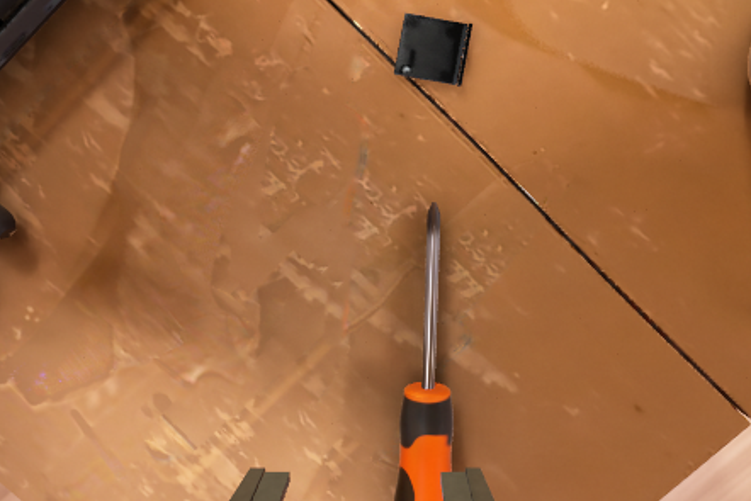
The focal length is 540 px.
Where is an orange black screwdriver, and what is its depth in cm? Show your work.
Position in the image: (422, 399)
Edges: (402, 393), (451, 396)
Span in pixels = √((451 - 402)² + (396 - 393)²) = 49 px
Actual span ≈ 2.0 cm
Depth = focal length × actual span / span in pixels = 540 × 2.0 / 49 = 22.0 cm
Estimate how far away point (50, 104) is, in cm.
21.7
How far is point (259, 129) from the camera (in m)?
0.22
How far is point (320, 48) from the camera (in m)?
0.21
